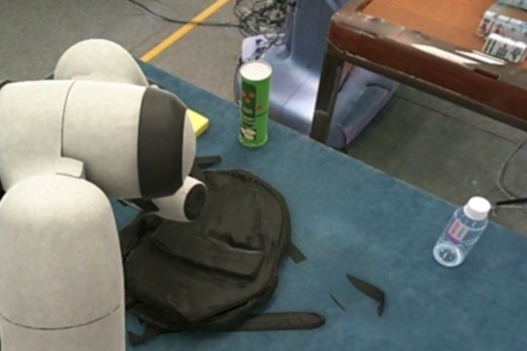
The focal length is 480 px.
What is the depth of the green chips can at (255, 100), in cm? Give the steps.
True span ≈ 20.3 cm
Endpoints: (255, 60), (255, 144)
Span in pixels = 144 - 60 = 84 px
Distance from the camera = focal length × true span / span in pixels = 480 × 20.3 / 84 = 116.0 cm
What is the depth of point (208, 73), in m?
2.59
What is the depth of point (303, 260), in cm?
101.6
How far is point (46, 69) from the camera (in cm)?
270.4
